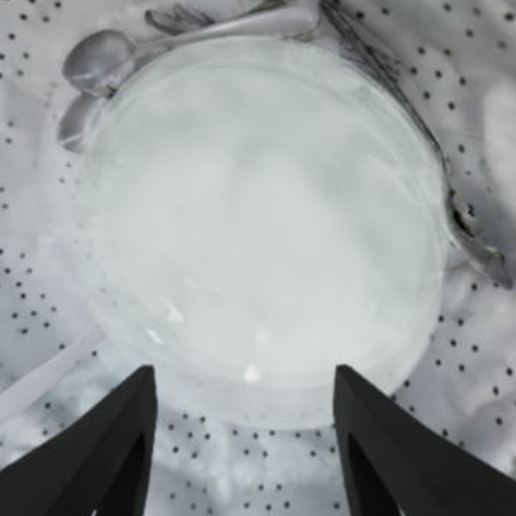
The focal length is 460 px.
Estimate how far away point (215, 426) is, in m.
0.36
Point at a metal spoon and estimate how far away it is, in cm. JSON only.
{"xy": [465, 239], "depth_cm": 22.2}
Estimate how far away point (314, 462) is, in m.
0.32
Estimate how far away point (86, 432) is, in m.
0.07
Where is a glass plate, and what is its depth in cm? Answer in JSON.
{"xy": [230, 234], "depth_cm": 29.2}
